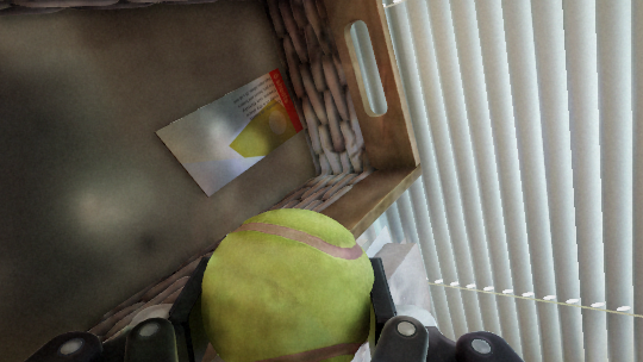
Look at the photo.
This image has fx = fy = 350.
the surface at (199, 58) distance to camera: 0.274 meters
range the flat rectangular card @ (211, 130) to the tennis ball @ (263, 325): 0.206 meters
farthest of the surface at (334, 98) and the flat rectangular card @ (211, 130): the surface at (334, 98)
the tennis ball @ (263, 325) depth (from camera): 0.099 meters
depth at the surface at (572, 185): 0.308 meters
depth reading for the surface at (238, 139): 0.295 meters
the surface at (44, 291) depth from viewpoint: 0.194 meters
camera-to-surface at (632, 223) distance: 0.284 meters
